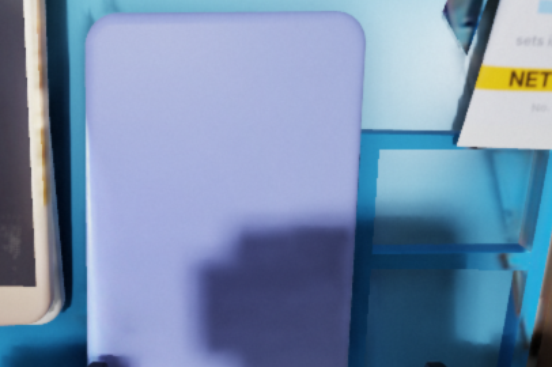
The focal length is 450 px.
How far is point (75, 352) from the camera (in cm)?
13.7
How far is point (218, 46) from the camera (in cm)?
10.7
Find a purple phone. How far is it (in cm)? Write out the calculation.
Location: (249, 133)
Opposite edges: (87, 284), (351, 284)
Span in the image = 351 − 87 = 264 px
Physical span ≈ 7.0 cm
Depth = focal length × physical span ÷ span in the image = 450 × 7.0 ÷ 264 = 11.9 cm
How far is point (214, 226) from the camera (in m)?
0.12
